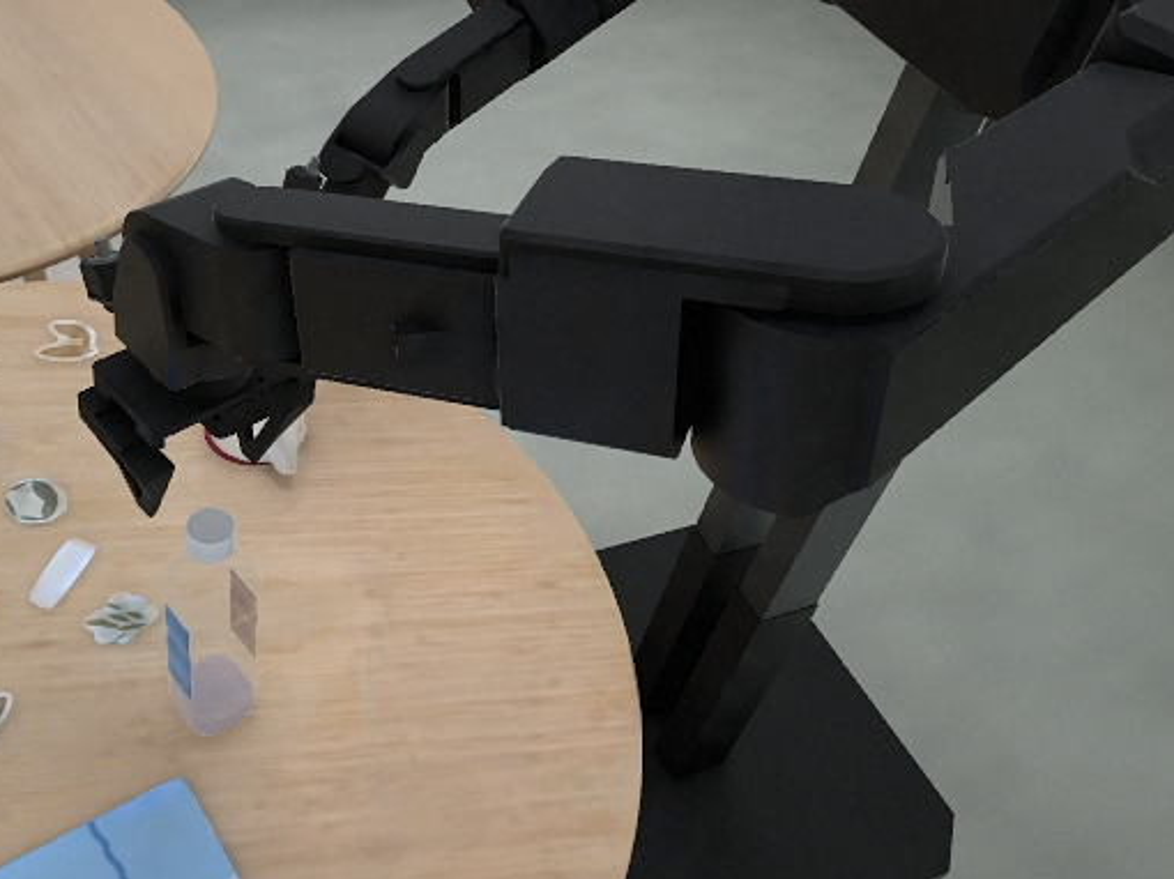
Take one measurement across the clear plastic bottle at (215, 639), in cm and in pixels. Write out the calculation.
Physical size ≈ 6.5 cm
Edge pixels: (166, 639), (257, 639)
Apparent size = 257 - 166 = 91 px
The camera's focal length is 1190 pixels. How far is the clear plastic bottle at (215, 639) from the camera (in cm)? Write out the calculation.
Depth = focal length × physical size / apparent size = 1190 × 6.5 / 91 = 85.0 cm
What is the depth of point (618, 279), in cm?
45.3
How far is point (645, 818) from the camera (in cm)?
149.5
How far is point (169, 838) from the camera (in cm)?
83.5
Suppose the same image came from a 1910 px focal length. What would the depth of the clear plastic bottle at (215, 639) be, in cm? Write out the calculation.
Depth = focal length × physical size / apparent size = 1910 × 6.5 / 91 = 136.4 cm
